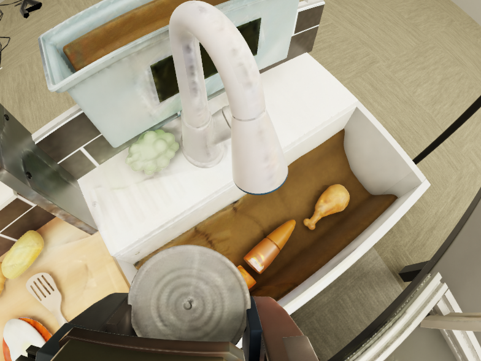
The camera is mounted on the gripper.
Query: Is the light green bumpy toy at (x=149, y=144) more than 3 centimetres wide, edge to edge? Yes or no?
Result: Yes
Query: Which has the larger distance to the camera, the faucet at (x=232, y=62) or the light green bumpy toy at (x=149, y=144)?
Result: light green bumpy toy
